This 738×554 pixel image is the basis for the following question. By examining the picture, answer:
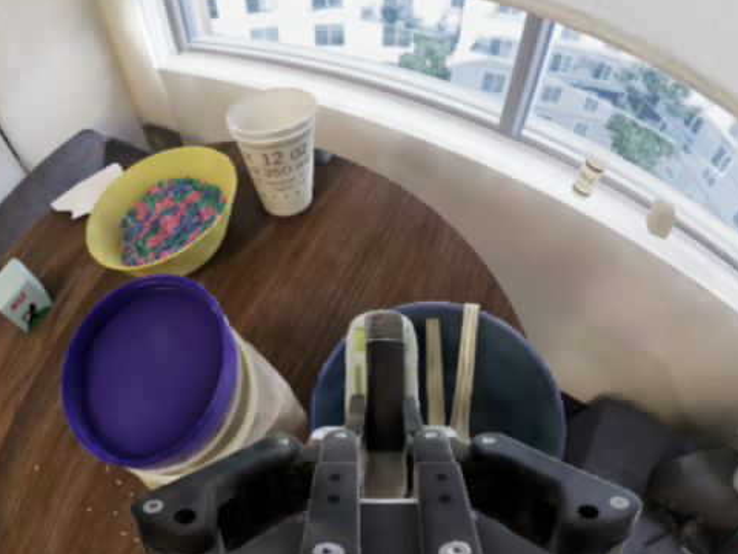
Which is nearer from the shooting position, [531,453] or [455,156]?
[531,453]

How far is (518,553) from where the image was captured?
6.3cm

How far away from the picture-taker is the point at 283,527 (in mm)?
75

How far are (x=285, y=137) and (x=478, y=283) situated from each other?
232 mm

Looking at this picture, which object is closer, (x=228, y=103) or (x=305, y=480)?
(x=305, y=480)

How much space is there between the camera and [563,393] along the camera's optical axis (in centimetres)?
122.4

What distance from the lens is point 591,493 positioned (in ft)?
0.248

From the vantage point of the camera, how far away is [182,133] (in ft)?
4.604

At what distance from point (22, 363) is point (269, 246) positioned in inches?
13.13

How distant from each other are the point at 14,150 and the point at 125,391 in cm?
168.5

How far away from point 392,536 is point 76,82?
1867 mm

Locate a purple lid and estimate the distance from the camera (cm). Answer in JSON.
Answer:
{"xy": [146, 410], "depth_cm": 14.7}

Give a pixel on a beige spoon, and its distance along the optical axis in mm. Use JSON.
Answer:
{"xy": [462, 385], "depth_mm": 267}

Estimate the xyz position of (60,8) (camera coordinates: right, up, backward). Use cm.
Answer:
(-119.9, 107.3, -89.0)

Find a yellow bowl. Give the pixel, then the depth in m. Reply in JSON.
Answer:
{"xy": [189, 163], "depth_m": 0.408}

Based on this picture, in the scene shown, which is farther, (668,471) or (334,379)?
(668,471)

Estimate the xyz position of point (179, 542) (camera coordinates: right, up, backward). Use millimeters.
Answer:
(-44, -59, -65)

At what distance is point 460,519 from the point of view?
69mm

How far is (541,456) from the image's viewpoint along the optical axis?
0.320 ft

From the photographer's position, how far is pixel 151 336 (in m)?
0.169

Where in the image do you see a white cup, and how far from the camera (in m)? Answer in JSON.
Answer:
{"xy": [279, 170], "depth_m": 0.357}
